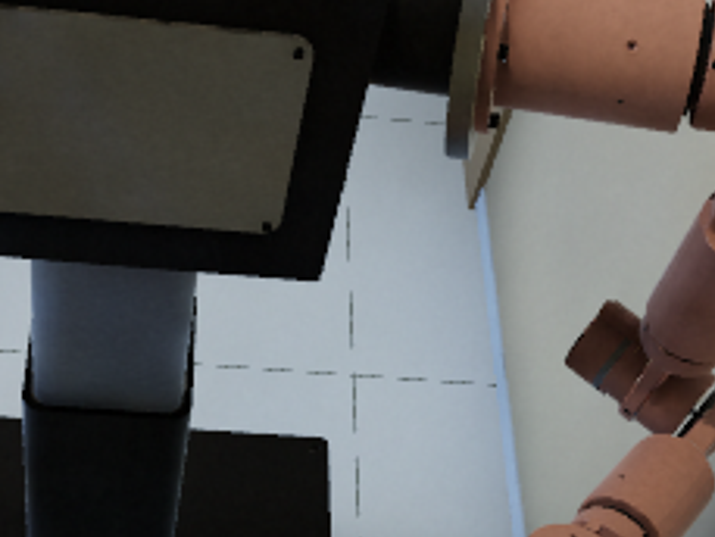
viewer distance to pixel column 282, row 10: 78.7 cm
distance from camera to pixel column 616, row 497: 94.4 cm
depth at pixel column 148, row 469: 120.6 cm
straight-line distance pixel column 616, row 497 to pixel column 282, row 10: 40.4 cm
